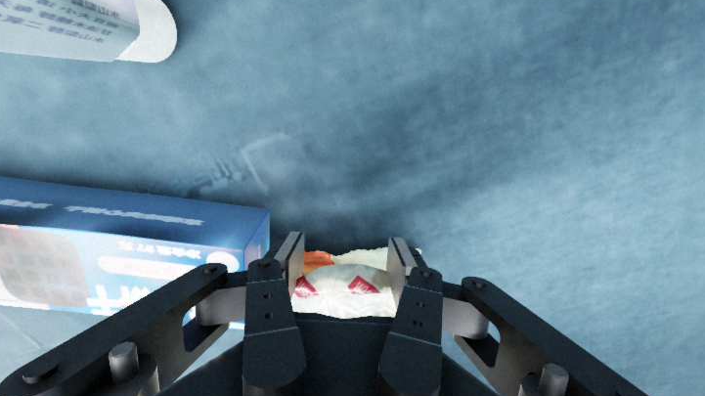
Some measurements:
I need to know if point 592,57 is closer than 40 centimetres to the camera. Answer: yes
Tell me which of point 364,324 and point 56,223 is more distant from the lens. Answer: point 56,223
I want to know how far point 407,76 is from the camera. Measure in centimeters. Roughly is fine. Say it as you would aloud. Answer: fifteen centimetres
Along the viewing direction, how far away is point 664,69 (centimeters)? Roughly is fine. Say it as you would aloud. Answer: fifteen centimetres
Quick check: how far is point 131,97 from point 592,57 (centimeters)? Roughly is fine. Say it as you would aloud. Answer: twenty-five centimetres
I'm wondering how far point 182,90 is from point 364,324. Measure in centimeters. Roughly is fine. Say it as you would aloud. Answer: sixteen centimetres
